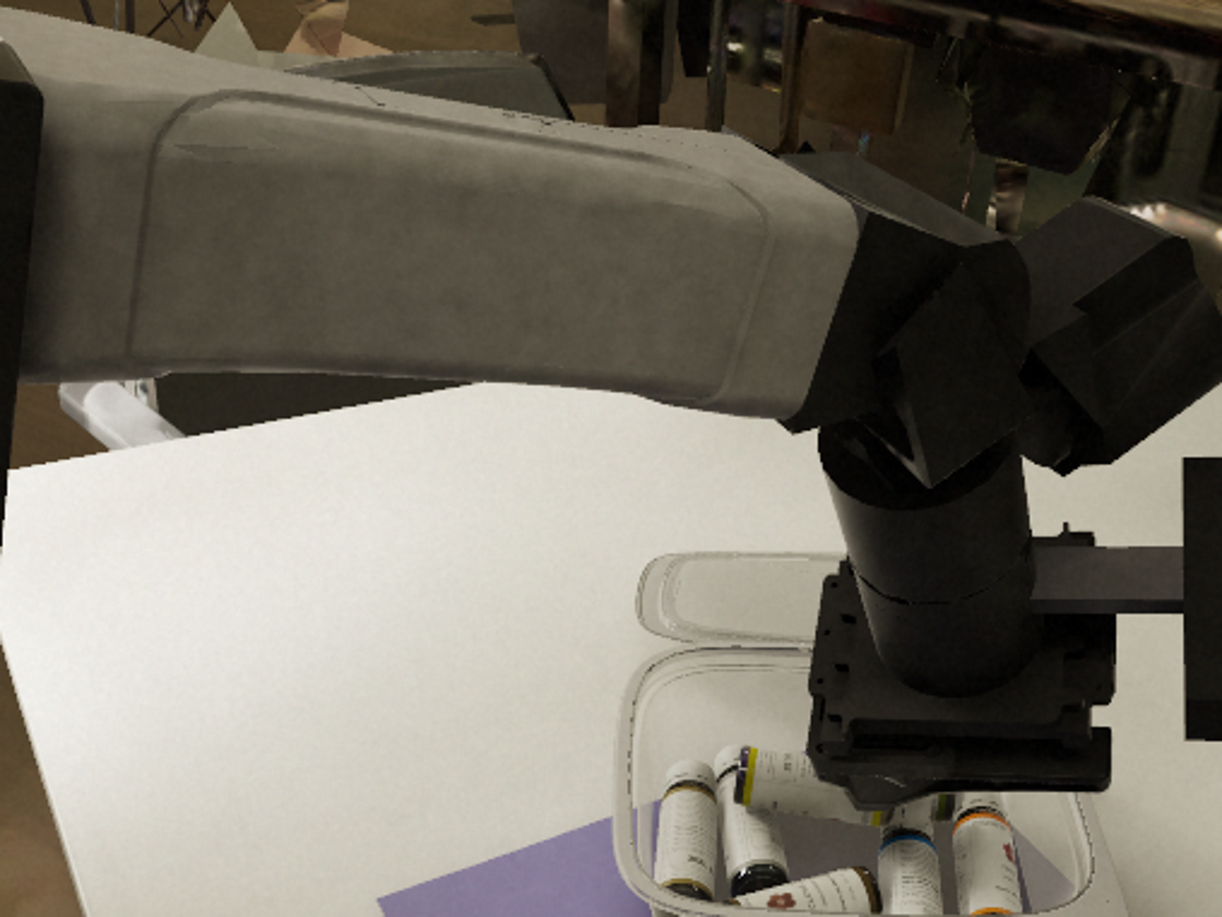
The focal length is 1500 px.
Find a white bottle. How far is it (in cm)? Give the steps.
Location: (994, 891)
Edges: (955, 864), (1014, 859)
Size in pixels = √((1014 − 955)² + (864 − 859)²) = 59 px
True size ≈ 2.3 cm
Distance from the camera = focal length × true size ÷ size in pixels = 1500 × 2.3 ÷ 59 = 58.5 cm
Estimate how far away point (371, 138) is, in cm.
28.9
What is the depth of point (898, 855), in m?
0.59
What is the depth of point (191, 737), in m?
0.67
